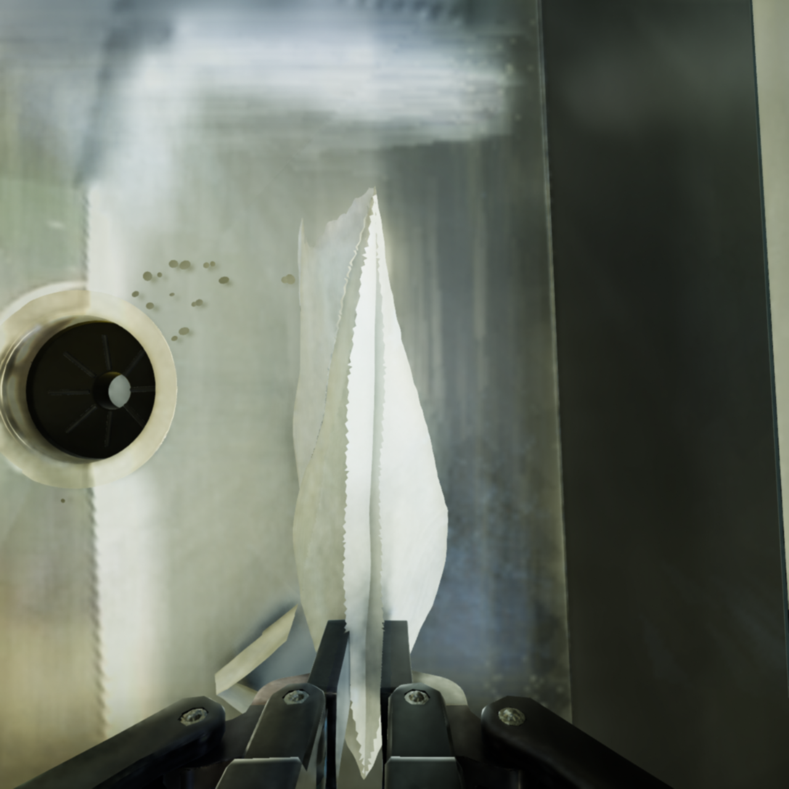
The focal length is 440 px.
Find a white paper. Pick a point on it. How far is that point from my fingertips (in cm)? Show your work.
Where the fingertips would meet: pixel (368, 653), depth ≈ 13.4 cm
White paper: pixel (386, 458), depth ≈ 12.7 cm
Ahead = object depth − fingertip depth = 12.7 − 13.4 = -0.7 cm
Right of the fingertips ≈ 0.6 cm
Down from the fingertips ≈ -6.0 cm
Straight-line distance = √(ahead² + right² + down²) = √((-0.7)² + 0.6² + (-6.0)²) = 6.1 cm
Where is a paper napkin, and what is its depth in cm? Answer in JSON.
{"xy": [247, 662], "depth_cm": 22.0}
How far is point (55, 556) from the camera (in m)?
0.25
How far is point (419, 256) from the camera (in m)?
0.26
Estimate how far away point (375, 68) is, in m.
0.26
